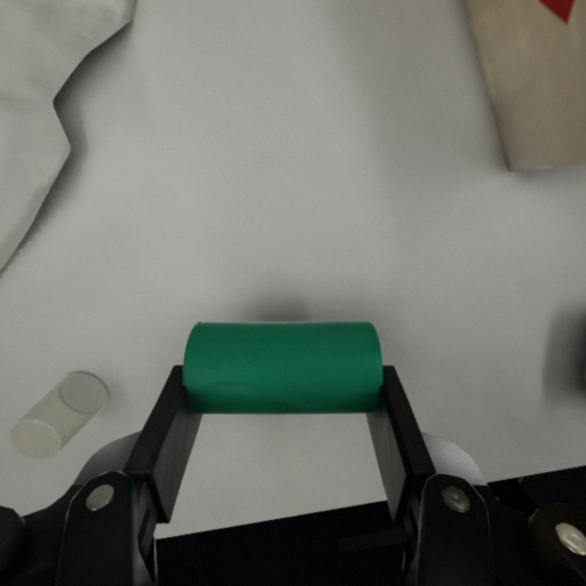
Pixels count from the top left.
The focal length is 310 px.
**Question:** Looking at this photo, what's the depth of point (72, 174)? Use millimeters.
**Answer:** around 126mm

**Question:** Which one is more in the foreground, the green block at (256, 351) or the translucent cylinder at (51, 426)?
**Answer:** the green block

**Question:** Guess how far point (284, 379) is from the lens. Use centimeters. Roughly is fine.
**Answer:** around 9cm

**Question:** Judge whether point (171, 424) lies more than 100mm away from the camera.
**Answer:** nope

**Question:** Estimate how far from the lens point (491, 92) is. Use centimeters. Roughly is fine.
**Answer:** around 11cm

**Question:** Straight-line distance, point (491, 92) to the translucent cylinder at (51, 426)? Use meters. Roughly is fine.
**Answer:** around 0.21m

